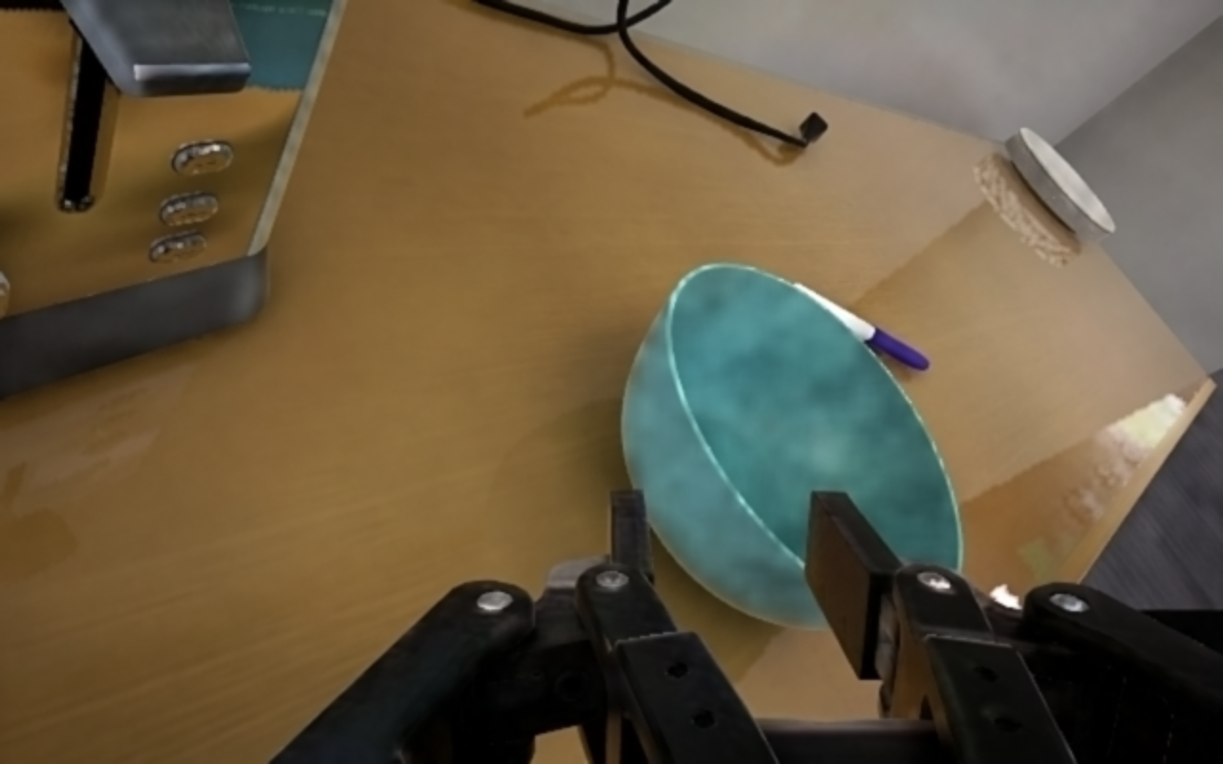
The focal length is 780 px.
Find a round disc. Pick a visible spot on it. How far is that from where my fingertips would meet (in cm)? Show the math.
Where the fingertips would meet: pixel (724, 529), depth ≈ 17.1 cm
Round disc: pixel (1069, 180), depth ≈ 138.7 cm
Ahead = object depth - fingertip depth = 138.7 - 17.1 = 121.6 cm
Right of the fingertips ≈ 79.2 cm
Down from the fingertips ≈ -39.2 cm
Total distance = √(ahead² + right² + down²) = √(121.6² + 79.2² + (-39.2)²) = 150.3 cm
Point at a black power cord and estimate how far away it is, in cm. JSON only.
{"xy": [815, 119], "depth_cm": 72.8}
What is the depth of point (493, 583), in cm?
12.1
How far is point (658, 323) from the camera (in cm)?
31.0
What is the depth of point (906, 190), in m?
0.865
